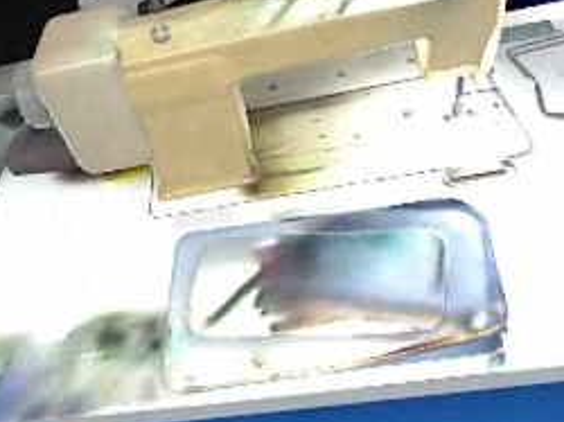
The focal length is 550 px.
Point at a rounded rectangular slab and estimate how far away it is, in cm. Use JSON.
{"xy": [289, 359], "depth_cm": 52.8}
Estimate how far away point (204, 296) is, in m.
0.582
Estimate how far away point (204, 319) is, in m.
0.563
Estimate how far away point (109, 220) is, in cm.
73.3
